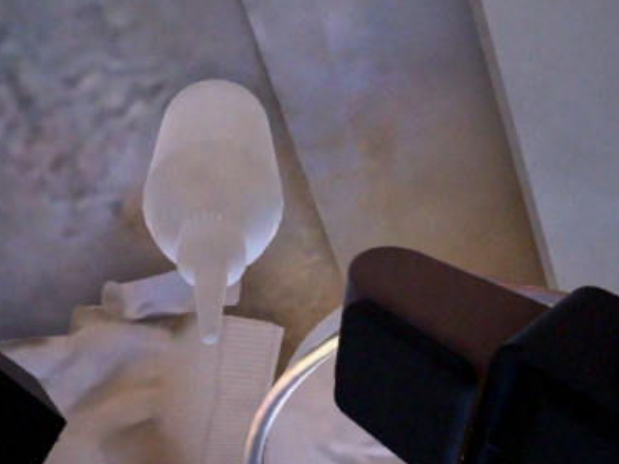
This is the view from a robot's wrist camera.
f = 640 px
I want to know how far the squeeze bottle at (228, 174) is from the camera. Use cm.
approximately 15.1 cm
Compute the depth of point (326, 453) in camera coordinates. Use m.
approximately 0.232 m
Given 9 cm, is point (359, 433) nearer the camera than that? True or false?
false
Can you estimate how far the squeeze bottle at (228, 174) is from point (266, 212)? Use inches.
approximately 0.5 in
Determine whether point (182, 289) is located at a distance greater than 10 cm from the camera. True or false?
true
